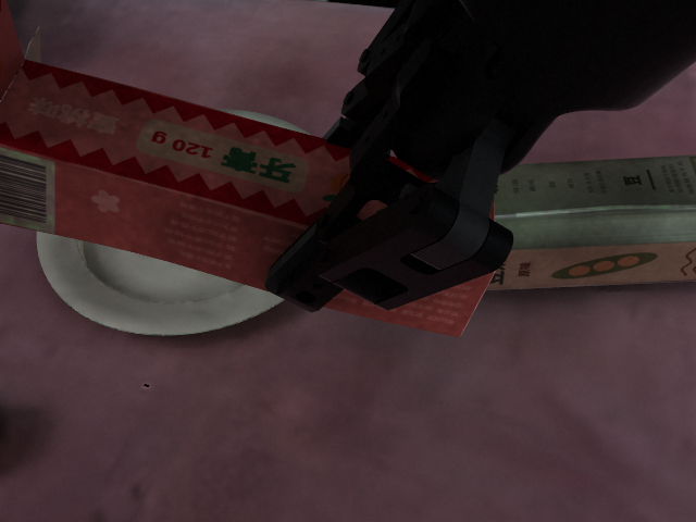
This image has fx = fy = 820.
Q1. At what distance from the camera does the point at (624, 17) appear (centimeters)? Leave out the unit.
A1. 17.3

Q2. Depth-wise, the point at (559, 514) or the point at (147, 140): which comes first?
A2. point at (147, 140)

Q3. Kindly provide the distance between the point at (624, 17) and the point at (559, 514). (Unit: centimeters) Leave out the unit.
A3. 24.7

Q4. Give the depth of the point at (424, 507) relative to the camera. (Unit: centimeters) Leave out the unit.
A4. 36.3

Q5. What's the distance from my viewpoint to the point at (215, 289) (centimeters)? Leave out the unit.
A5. 45.0

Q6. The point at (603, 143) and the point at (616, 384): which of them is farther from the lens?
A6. point at (603, 143)

